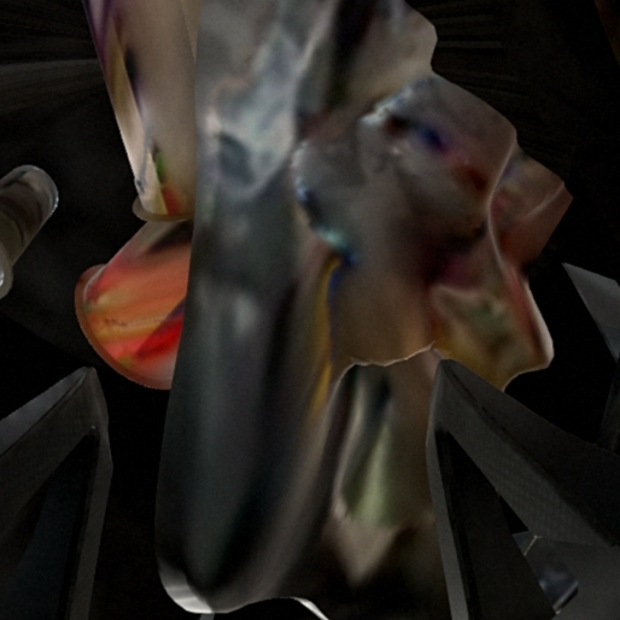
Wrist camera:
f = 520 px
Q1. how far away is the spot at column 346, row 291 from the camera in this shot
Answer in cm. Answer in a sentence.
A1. Looking through the camera, the spot at column 346, row 291 is about 16.6 cm away.

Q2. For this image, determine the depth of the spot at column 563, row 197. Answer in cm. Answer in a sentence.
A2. From where the picture was taken, the spot at column 563, row 197 is about 16.4 cm away.

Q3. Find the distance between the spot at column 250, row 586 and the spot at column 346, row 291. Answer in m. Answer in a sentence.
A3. Between the spot at column 250, row 586 and the spot at column 346, row 291, the distance is 0.101 m.

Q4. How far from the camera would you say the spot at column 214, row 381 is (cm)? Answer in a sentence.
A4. The distance between the lens and the spot at column 214, row 381 is 10.6 cm.

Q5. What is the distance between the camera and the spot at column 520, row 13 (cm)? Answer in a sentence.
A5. From where the picture was taken, the spot at column 520, row 13 is about 14.5 cm away.

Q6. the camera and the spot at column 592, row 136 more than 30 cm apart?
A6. Nope.

